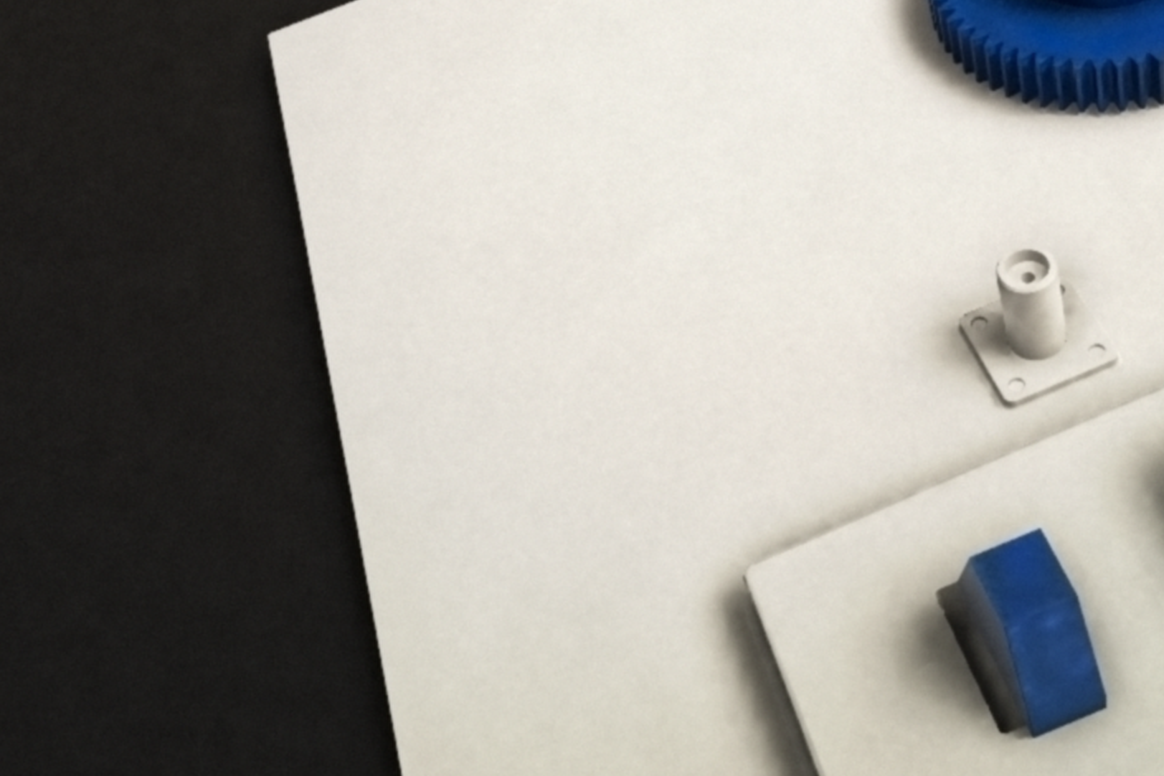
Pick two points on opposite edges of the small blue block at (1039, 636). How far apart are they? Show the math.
True span ≈ 2.2 cm
Edges: (994, 546), (1080, 718)
Span in pixels = √((1080 − 994)² + (718 − 546)²) = 192 px
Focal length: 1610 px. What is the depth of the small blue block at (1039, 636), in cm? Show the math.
Depth = focal length × true span / span in pixels = 1610 × 2.2 / 192 = 18.4 cm
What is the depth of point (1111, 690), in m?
0.18
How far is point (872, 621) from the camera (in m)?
0.20
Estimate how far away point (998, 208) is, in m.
0.25
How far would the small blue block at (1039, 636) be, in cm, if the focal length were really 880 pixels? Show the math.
Depth = focal length × true span / span in pixels = 880 × 2.2 / 192 = 10.1 cm
